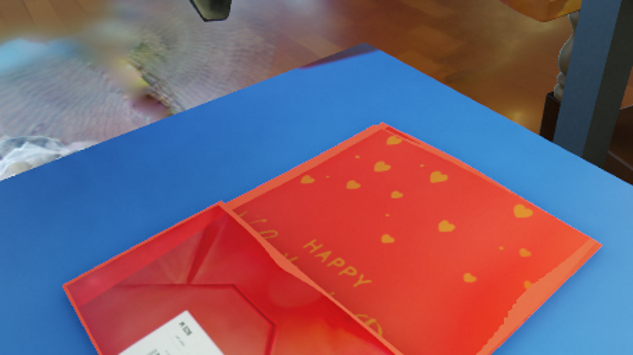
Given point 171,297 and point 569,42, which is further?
point 569,42

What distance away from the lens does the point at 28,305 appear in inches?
11.65

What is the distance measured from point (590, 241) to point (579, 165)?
0.078 meters

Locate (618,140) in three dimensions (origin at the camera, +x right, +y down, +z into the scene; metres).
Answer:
(0.448, -0.054, 0.721)

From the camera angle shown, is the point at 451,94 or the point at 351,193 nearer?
the point at 351,193

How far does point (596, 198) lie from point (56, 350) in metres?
0.314

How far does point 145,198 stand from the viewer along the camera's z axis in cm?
35.7

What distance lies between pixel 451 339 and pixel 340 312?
5.3 centimetres

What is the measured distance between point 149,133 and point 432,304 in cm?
27.4

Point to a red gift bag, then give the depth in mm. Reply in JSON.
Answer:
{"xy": [407, 258], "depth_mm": 279}

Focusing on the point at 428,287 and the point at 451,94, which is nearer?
the point at 428,287

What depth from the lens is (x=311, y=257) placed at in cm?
28.8

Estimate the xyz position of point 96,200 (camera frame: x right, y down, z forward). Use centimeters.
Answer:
(-14.9, 1.5, 36.2)

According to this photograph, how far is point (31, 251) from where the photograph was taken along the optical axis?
33.0cm

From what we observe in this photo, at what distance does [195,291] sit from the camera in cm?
27.1

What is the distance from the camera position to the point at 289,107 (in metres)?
0.430

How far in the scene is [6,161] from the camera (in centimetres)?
117.2

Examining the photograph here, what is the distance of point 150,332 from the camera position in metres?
0.254
